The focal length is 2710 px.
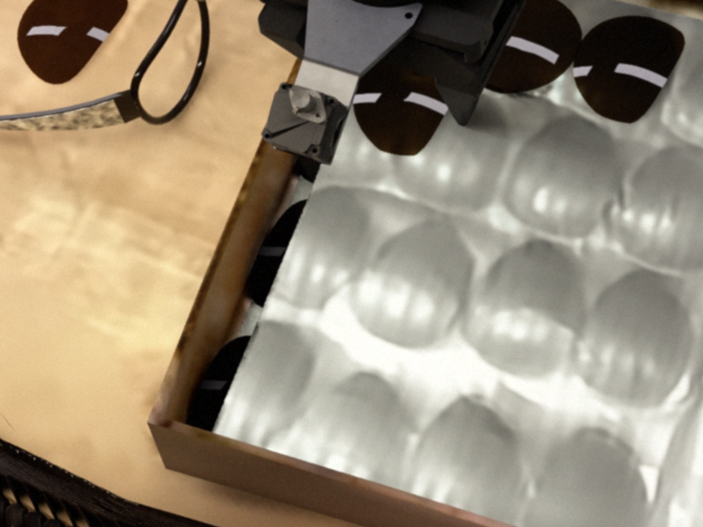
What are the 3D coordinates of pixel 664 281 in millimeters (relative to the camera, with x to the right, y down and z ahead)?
(135, 8, 1166)

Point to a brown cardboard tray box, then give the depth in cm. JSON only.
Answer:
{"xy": [226, 307], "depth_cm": 117.2}

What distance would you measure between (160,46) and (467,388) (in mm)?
209

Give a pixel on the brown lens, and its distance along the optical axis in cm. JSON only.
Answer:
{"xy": [641, 48], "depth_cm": 122.3}

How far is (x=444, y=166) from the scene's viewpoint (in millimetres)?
1201

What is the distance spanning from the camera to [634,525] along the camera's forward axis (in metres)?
1.107

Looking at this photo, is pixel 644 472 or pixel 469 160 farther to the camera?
pixel 469 160

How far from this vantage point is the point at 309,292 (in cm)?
117.2

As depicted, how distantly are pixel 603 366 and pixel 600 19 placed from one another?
7.08 inches

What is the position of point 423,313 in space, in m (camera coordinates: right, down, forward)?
(0.031, 0.021, 1.164)

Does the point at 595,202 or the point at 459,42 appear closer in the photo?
the point at 459,42

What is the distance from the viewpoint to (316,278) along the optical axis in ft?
3.856

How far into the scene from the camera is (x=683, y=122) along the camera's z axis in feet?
3.959

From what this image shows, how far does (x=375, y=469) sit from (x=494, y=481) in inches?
1.96

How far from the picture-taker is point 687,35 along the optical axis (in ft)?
4.037

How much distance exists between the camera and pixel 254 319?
118.1 cm

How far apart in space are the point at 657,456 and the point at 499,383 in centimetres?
7.4

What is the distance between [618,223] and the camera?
1.182 metres
